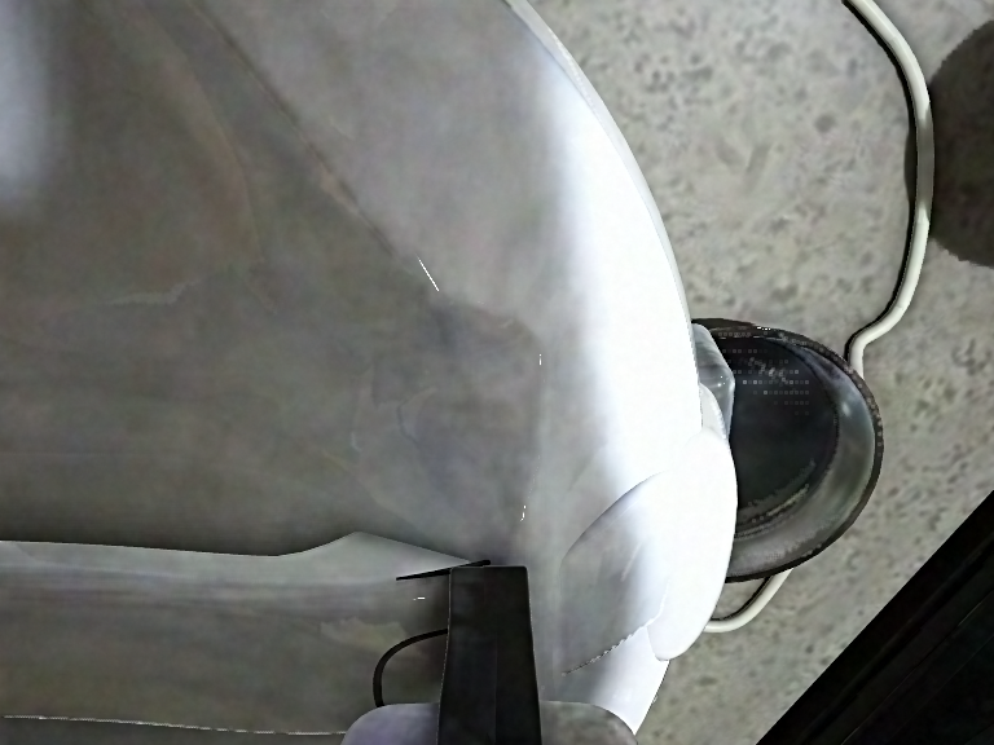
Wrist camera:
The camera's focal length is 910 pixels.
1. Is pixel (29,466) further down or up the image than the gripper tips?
up
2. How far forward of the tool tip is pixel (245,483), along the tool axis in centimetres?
1.7 cm
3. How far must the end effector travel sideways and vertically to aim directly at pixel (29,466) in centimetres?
left: 7.8 cm, then up: 1.6 cm
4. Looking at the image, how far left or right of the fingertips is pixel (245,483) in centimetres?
left: 4.1 cm
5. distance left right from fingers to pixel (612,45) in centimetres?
right: 4.7 cm
